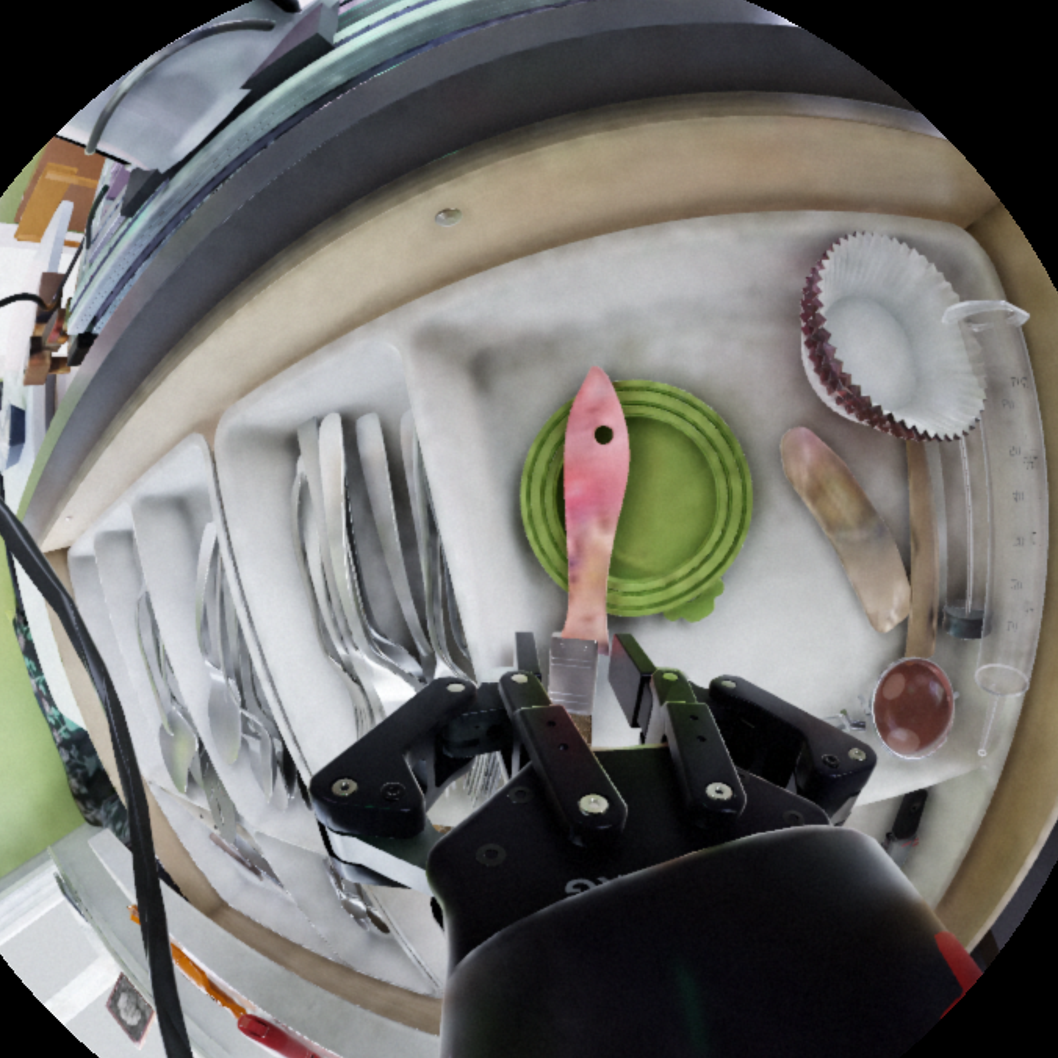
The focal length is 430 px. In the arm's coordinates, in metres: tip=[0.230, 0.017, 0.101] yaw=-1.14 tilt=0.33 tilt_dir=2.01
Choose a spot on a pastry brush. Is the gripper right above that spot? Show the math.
Pastry brush: at (589, 504)
Spot straight below the gripper: (573, 649)
Offset right in the picture ≈ 0.001 m
Offset up in the picture ≈ 0.059 m
Picture right, in the arm's axes = (cos(yaw), sin(yaw)) = (cos(-1.14), sin(-1.14)) = (0.418, -0.909)
Picture up, in the arm's axes = (-sin(yaw), cos(yaw)) = (0.909, 0.418)
Move = offset right × picture right + offset up × picture up = 0.001 × (0.418, -0.909) + 0.059 × (0.909, 0.418) = (0.054, 0.024) m
New position = tip + move = (0.230, 0.017) + (0.054, 0.024) = (0.284, 0.041) m
Length of the move = √(0.054² + 0.024²) = 0.059 m
Lined up (within 0.02 m)? 0.059 ≥ 0.02, so no
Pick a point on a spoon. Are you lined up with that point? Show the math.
Spoon: at (266, 764)
Spot straight below the gripper: (573, 649)
Offset right in the picture ≈ -0.207 m
Offset up in the picture ≈ -0.136 m
Picture right, in the arm's axes = (cos(yaw), sin(yaw)) = (cos(-1.14), sin(-1.14)) = (0.418, -0.909)
Picture up, in the arm's axes = (-sin(yaw), cos(yaw)) = (0.909, 0.418)
Move = offset right × picture right + offset up × picture up = -0.207 × (0.418, -0.909) + (-0.136) × (0.909, 0.418) = (-0.210, 0.131) m
New position = tip + move = (0.230, 0.017) + (-0.210, 0.131) = (0.020, 0.148) m
Length of the move = √((-0.210)² + 0.131²) = 0.248 m
Lined up (within 0.02 m)? 0.248 ≥ 0.02, so no
